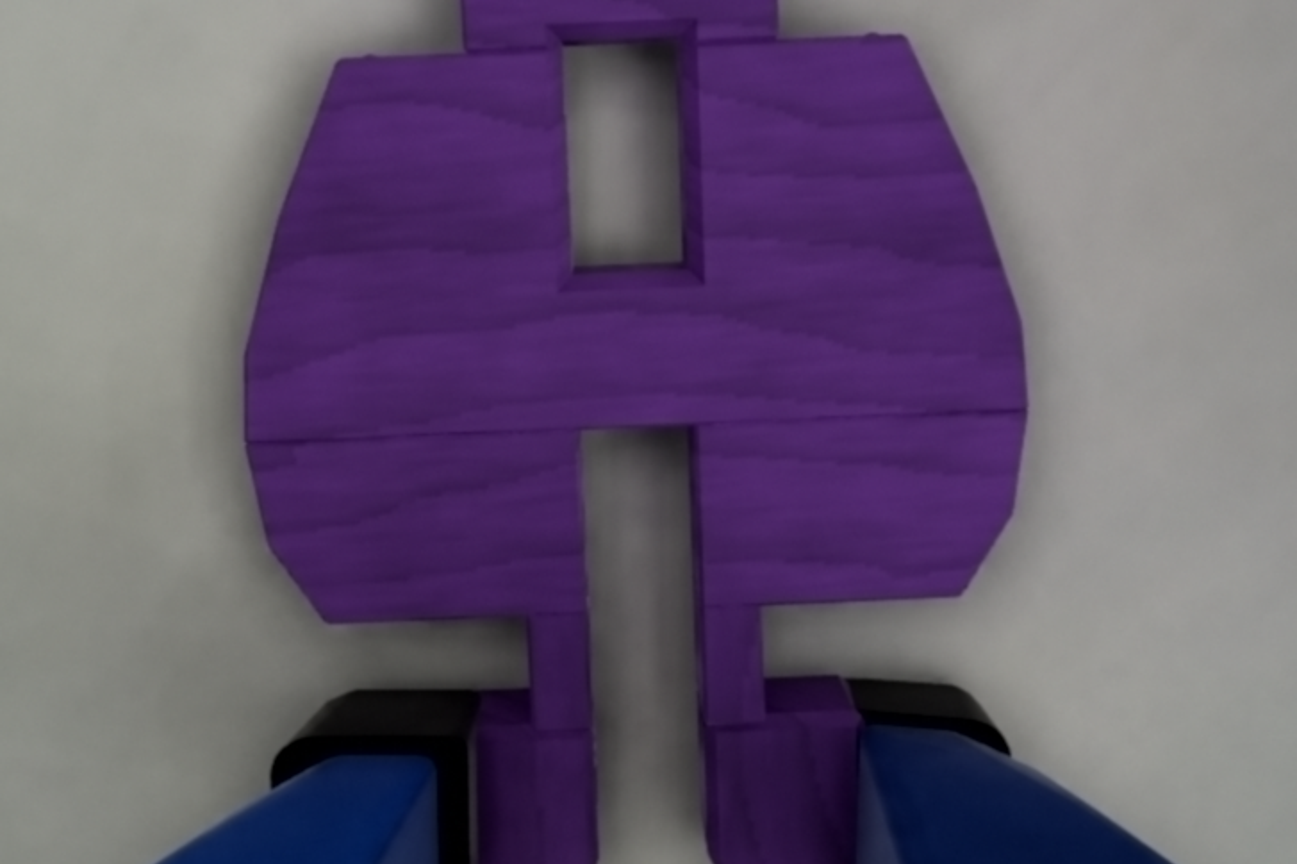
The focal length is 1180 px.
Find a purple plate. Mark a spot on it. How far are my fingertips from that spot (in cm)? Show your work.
Where the fingertips would meet: at (664, 765), depth ≈ 8.7 cm
Purple plate: at (468, 379), depth ≈ 7.7 cm
Forward = object depth - fingertip depth = 7.7 - 8.7 = -1.0 cm
Right of the fingertips ≈ -1.3 cm
Down from the fingertips ≈ -2.9 cm
Straight-line distance = sqrt(forward^2 + right^2 + down^2) = sqrt((-1.0)^2 + (-1.3)^2 + (-2.9)^2) = 3.3 cm
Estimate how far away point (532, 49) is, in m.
0.075
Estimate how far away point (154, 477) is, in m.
0.086
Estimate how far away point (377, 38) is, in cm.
8.2
